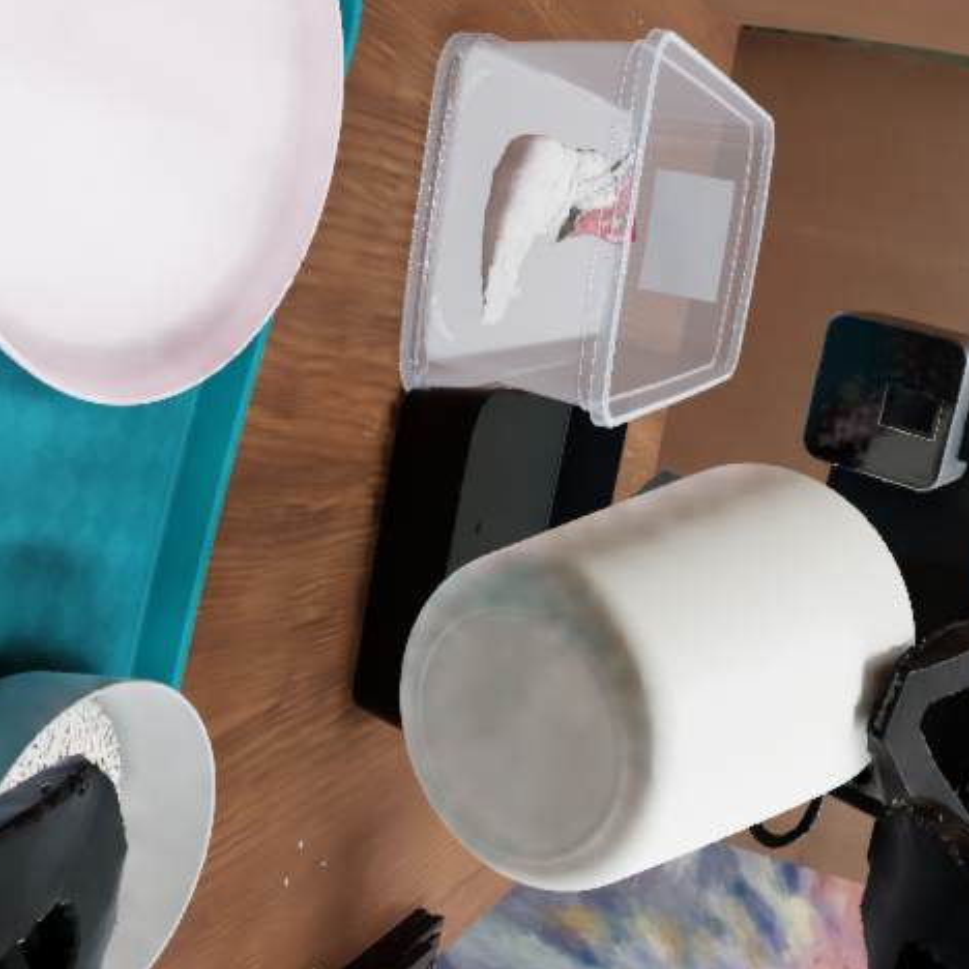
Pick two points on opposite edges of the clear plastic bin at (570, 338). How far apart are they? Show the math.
Actual span: about 16.7 cm
Edges: (576, 405), (629, 41)
Span in the image = sqrt((629 - 576)^2 + (405 - 41)^2) = 368 px
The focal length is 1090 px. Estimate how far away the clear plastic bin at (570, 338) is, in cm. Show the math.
Depth = focal length * actual span / span in the image = 1090 * 16.7 / 368 = 49.5 cm
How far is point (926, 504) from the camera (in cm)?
29.5
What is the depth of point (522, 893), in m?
1.15
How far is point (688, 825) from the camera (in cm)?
16.6
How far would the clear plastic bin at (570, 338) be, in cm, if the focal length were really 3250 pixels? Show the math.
Depth = focal length * actual span / span in the image = 3250 * 16.7 / 368 = 147.5 cm
